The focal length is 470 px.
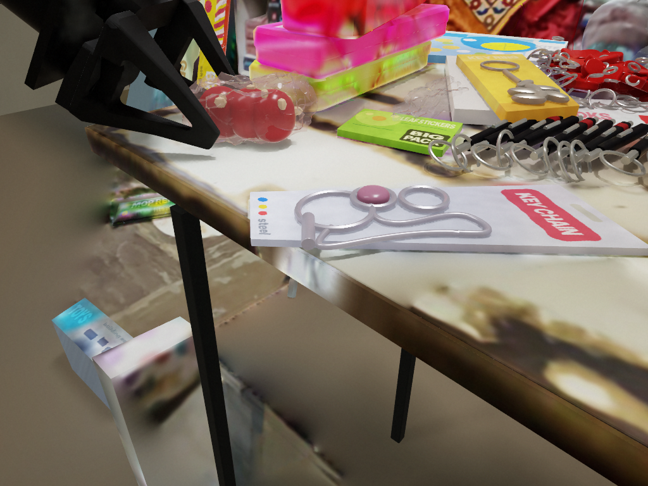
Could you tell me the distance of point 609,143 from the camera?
272mm

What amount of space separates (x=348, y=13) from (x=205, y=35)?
0.095 m

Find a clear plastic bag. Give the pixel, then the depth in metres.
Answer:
(283,108), 0.280 metres

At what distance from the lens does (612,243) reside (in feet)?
0.656

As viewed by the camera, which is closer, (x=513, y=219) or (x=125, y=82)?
(x=513, y=219)

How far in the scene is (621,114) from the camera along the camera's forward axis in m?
0.329

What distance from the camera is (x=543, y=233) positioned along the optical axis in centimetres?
20.7

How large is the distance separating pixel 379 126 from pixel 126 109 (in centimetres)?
15.9

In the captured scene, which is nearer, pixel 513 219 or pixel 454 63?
pixel 513 219

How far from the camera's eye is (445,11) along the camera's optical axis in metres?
0.440

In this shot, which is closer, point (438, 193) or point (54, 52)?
point (438, 193)

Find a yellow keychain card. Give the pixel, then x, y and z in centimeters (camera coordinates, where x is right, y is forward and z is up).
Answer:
(507, 92), at (12.6, 32.2, 10.3)

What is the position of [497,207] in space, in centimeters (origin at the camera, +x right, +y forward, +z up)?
(8.3, 22.6, 1.7)

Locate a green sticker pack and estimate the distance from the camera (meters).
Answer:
[374, 124], 0.320 meters

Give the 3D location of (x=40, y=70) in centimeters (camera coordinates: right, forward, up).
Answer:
(-15.7, 26.0, 9.5)

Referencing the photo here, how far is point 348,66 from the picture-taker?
1.132 ft

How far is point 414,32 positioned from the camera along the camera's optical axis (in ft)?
1.328

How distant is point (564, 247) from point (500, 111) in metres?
0.138

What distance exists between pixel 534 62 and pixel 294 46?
10.43 inches

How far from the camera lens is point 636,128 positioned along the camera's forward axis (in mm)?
287
